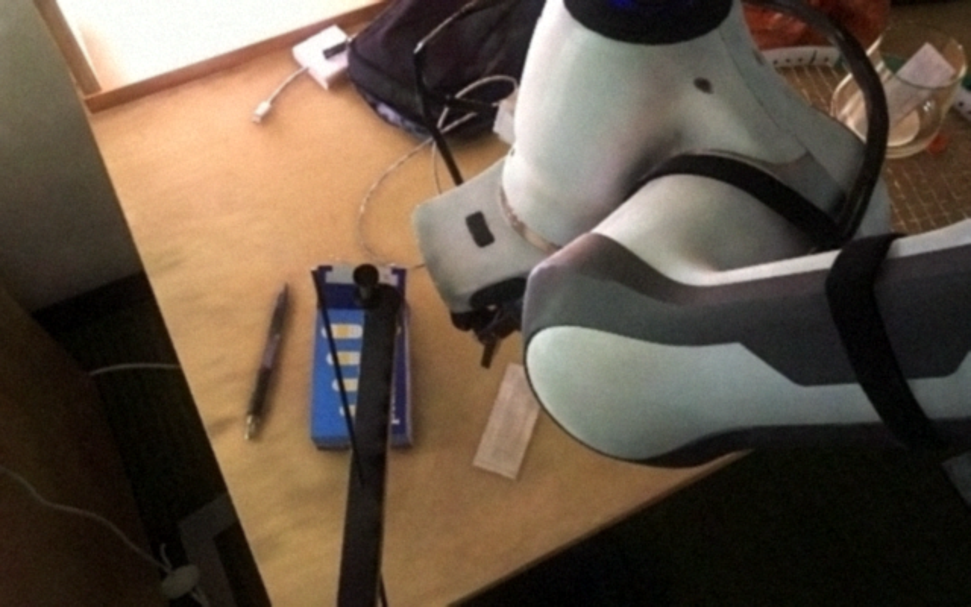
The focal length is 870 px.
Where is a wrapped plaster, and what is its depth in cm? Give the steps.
Location: (510, 419)
Edge pixels: (491, 413), (532, 427)
Span in the image = sqrt((532 - 491)^2 + (427 - 413)^2) = 43 px
Physical span ≈ 3.4 cm
Distance from the camera = focal length * physical span / span in the image = 870 * 3.4 / 43 = 68.8 cm
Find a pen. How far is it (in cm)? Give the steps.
Location: (255, 396)
Edge pixels: (248, 439), (284, 283)
Span in the image = sqrt((284 - 248)^2 + (439 - 283)^2) = 160 px
Physical span ≈ 13.7 cm
Distance from the camera = focal length * physical span / span in the image = 870 * 13.7 / 160 = 74.5 cm
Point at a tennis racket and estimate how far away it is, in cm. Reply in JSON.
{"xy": [798, 53], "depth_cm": 86.1}
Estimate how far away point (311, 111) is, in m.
0.837
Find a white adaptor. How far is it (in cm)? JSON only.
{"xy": [317, 62], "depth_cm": 84.5}
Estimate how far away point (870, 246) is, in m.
0.247
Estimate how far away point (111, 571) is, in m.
1.125
